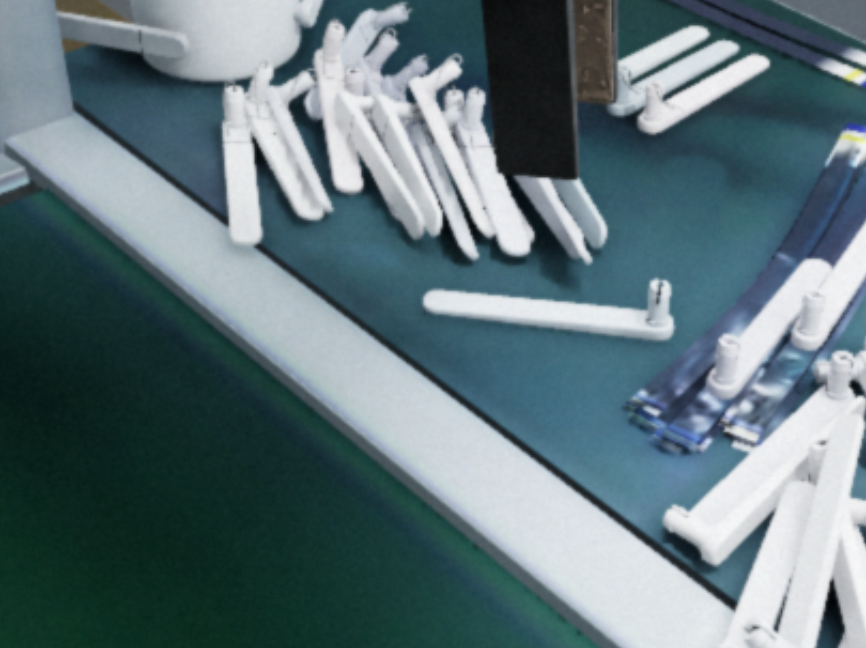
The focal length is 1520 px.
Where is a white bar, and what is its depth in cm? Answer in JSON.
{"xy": [582, 317], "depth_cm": 62.9}
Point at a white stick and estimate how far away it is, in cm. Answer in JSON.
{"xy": [398, 150], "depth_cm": 69.7}
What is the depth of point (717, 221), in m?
0.70
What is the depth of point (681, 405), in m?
0.59
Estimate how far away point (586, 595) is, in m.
0.52
